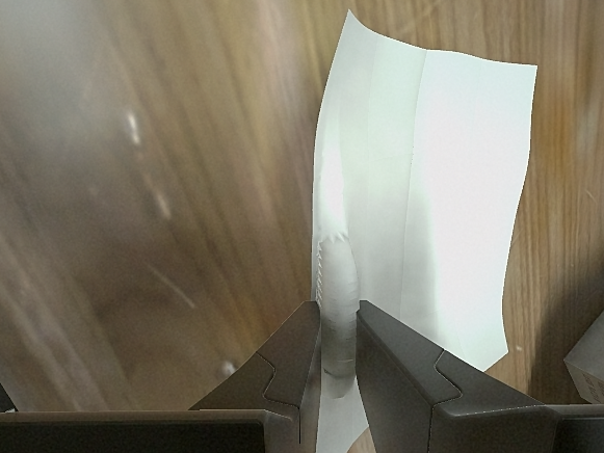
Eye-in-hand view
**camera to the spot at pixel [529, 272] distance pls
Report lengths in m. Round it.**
0.22 m.

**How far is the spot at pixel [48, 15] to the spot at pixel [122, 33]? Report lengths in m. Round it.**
0.02 m.

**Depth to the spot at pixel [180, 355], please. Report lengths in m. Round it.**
0.14 m.

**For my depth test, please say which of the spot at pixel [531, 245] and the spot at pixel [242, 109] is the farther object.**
The spot at pixel [531, 245].

